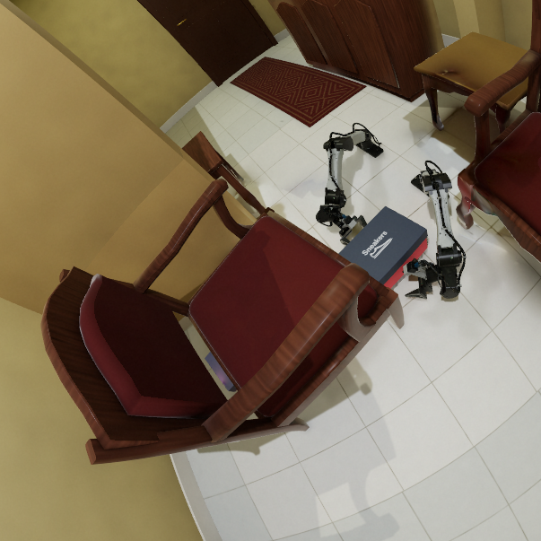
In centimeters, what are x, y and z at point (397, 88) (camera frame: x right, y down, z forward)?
(75.7, -108.2, 134.0)

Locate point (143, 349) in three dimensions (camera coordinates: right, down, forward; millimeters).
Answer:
(-310, 192, 631)

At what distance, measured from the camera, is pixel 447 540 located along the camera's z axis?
21.42 inches

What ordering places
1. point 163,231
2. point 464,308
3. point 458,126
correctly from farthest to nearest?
point 458,126 → point 163,231 → point 464,308

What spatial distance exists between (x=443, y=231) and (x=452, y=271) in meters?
0.138

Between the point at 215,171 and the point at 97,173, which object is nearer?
the point at 97,173

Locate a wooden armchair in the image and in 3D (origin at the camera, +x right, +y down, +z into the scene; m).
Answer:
(274, 356), at (0.009, 0.181, 0.581)

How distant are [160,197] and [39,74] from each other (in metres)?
0.628

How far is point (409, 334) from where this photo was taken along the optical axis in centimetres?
97.2

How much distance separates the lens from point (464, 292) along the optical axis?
91.2cm

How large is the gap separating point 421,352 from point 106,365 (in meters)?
0.994

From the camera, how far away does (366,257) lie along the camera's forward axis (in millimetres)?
1016

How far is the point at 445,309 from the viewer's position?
932mm

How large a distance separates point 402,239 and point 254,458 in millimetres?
1090

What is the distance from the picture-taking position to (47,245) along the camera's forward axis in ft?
2.850

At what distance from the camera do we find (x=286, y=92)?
207.6 centimetres

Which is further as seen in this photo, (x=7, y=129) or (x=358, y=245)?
(x=358, y=245)

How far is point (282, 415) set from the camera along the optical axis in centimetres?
77.0
